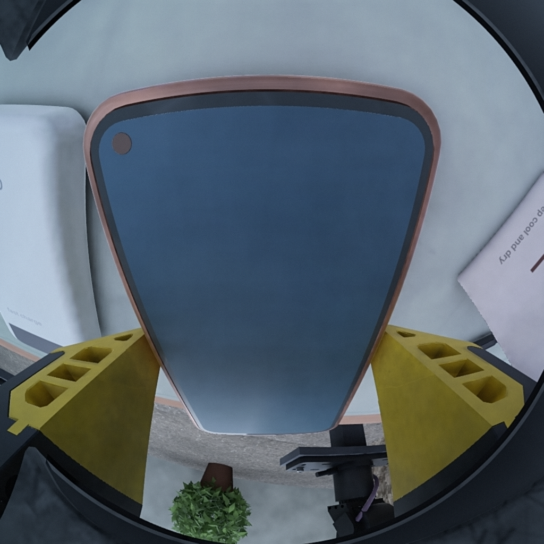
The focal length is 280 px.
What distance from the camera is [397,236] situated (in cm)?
6.1

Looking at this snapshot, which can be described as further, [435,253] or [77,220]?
[435,253]

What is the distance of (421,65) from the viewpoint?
6.7 cm

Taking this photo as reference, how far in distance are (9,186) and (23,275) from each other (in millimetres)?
45

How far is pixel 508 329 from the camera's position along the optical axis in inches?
3.59

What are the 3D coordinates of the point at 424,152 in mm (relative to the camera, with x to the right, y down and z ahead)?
(33, -25, 49)

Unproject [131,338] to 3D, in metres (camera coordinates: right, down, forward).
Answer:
(-0.046, 0.022, 0.081)

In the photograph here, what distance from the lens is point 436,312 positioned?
14.5 centimetres

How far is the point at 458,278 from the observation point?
126 millimetres

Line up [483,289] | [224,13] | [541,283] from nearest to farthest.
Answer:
1. [224,13]
2. [541,283]
3. [483,289]

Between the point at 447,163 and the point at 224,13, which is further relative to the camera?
the point at 447,163

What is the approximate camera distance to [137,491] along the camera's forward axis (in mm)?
63

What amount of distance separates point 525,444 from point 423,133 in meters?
0.056

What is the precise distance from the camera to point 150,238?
60 mm

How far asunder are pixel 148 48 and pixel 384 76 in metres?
0.080

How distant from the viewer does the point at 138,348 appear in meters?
0.081
